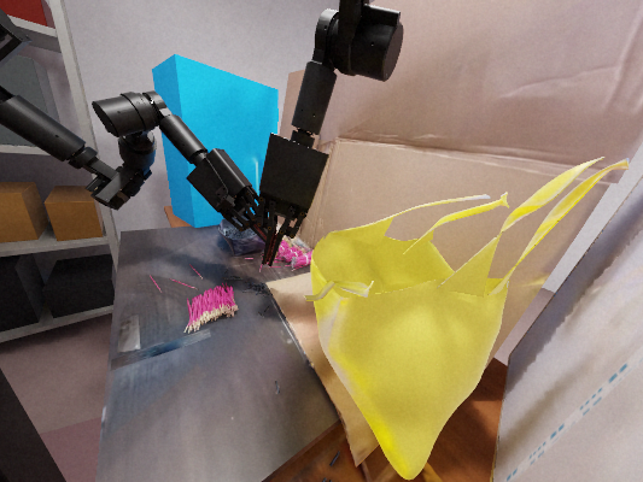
**Question:** The surface at (83,24) — depth?
**Answer:** 121.0 cm.

**Question:** How far into the scene is the surface at (479,346), counting from the camera?
**Answer:** 25.6 cm.

**Question:** The yellow plastic bag at (414,325) — depth?
**Answer:** 23.3 cm.

**Question:** In the actual world, the yellow plastic bag at (414,325) is how far from the surface at (206,433)?
**Answer:** 30.9 cm.

**Question:** Under 30 cm from the camera, the surface at (196,278)?
**Answer:** No.

